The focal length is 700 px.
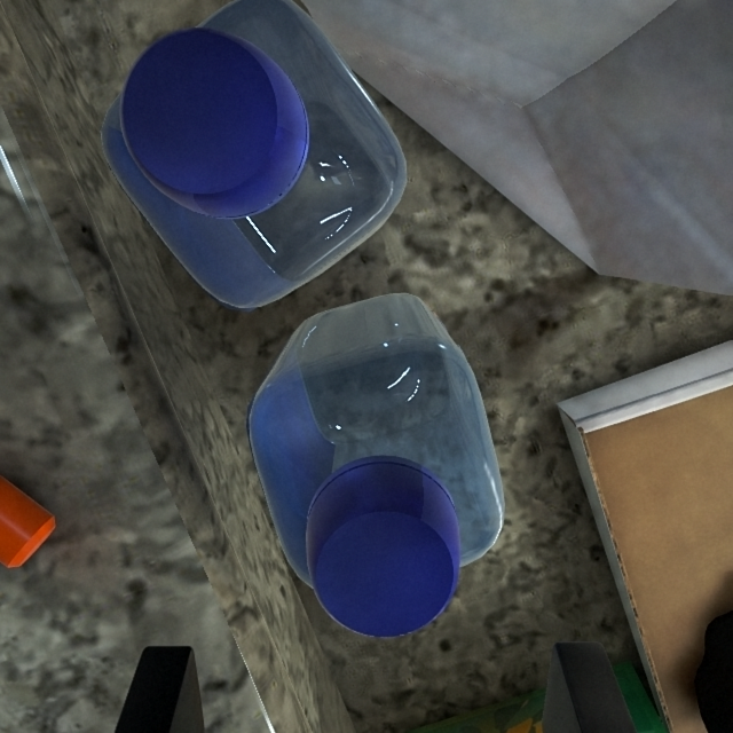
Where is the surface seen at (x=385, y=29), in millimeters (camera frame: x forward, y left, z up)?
(189, -5, 91)

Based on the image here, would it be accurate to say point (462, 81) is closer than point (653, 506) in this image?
Yes

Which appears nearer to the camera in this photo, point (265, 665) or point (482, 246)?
point (265, 665)

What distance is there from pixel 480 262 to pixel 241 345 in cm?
10.9

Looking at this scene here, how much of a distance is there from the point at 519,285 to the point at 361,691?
20.4 cm

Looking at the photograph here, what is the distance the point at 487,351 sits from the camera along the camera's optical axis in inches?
11.95

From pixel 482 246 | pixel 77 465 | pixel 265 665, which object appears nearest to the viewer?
pixel 77 465

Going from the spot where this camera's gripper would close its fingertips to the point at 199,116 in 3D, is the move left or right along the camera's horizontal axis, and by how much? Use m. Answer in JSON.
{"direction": "left", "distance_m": 0.028}

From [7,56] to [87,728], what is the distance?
189 mm

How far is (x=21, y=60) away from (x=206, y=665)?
17.7 centimetres

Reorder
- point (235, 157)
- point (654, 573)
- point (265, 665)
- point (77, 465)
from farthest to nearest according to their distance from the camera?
1. point (654, 573)
2. point (265, 665)
3. point (77, 465)
4. point (235, 157)

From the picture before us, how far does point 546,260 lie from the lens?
0.297 meters

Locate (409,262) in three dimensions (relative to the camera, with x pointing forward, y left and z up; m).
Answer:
(0.297, -0.018, 0.044)

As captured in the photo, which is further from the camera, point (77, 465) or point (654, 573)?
point (654, 573)

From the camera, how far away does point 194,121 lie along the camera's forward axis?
113mm

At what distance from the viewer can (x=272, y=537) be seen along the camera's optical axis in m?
0.312

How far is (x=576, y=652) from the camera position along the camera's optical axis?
102 millimetres

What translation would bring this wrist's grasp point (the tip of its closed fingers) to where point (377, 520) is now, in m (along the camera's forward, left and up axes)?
(0.013, -0.001, 0.021)

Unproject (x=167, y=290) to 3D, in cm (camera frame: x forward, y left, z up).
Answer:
(29.2, 8.3, 3.2)

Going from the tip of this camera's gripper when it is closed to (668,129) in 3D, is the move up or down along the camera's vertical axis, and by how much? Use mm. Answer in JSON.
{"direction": "up", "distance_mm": 93}

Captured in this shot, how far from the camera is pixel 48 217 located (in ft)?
0.601

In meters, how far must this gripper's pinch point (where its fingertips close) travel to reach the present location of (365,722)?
0.255

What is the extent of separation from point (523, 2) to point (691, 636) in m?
0.304

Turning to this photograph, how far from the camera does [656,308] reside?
0.301 m

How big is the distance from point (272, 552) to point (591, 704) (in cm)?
22.5

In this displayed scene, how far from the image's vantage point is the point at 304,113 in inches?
5.02

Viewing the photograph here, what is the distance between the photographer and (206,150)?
113 mm
